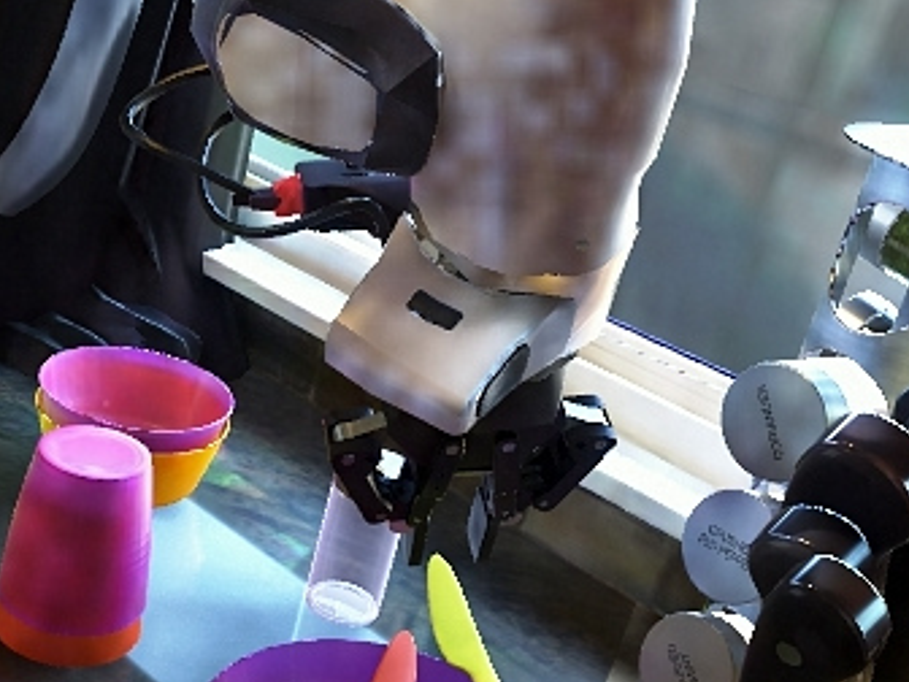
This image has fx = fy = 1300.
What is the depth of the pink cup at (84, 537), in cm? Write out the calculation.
Real span ≈ 10.3 cm
Edge pixels: (60, 635), (111, 430)
Span in pixels = sqrt((111 - 60)^2 + (635 - 430)^2) = 211 px
Distance from the camera = focal length * real span / span in pixels = 1300 * 10.3 / 211 = 63.5 cm
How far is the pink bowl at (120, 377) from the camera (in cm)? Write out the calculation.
Real span ≈ 11.8 cm
Edge pixels: (40, 369), (224, 423)
Span in pixels = sqrt((224 - 40)^2 + (423 - 369)^2) = 192 px
Distance from the camera = focal length * real span / span in pixels = 1300 * 11.8 / 192 = 79.9 cm
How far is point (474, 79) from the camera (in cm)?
42.9
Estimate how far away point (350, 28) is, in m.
0.436
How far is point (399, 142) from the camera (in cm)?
45.4
